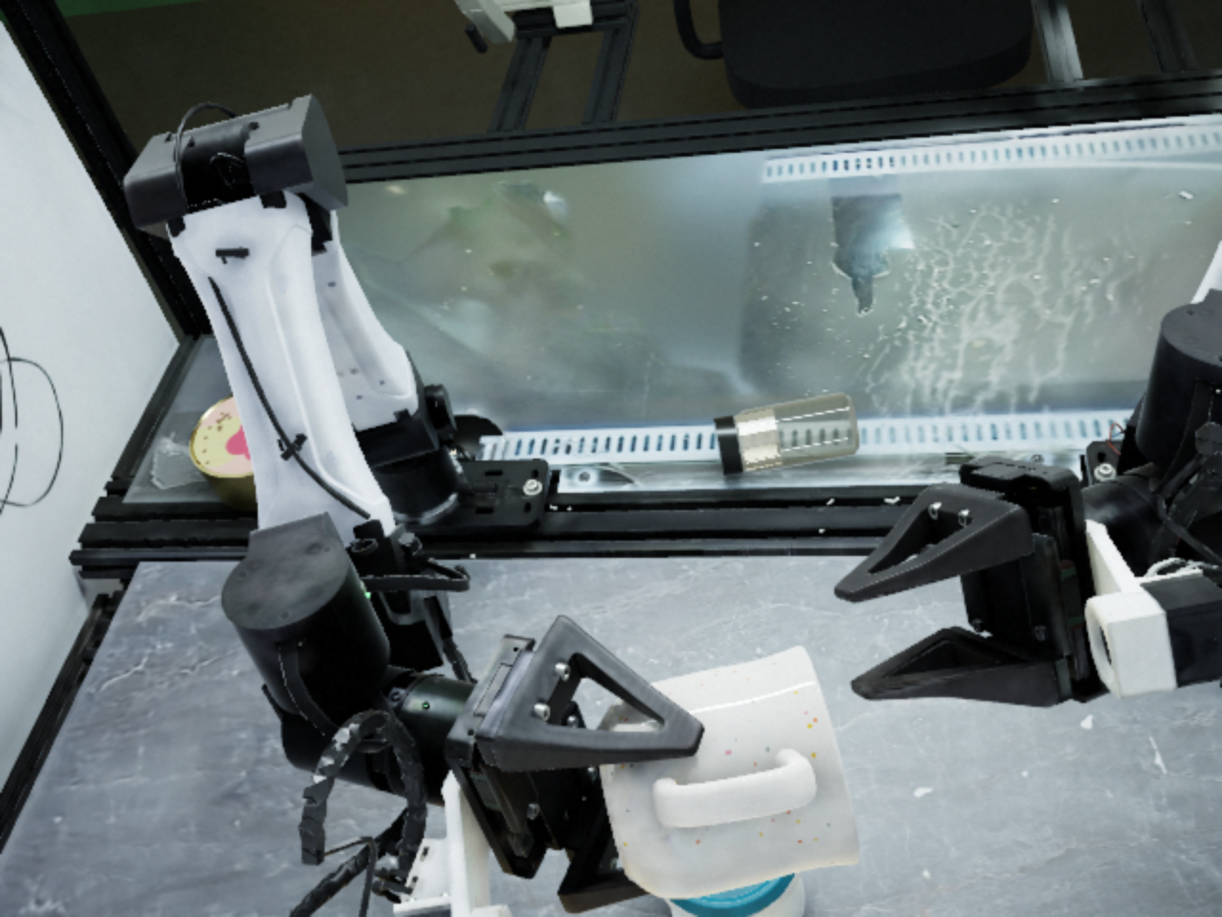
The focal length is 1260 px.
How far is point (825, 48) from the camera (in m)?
1.958
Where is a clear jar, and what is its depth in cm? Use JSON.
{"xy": [825, 426], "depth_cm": 95.7}
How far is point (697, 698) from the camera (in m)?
0.514
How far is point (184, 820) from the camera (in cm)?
87.9
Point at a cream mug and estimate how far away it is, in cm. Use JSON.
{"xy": [736, 812], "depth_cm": 45.8}
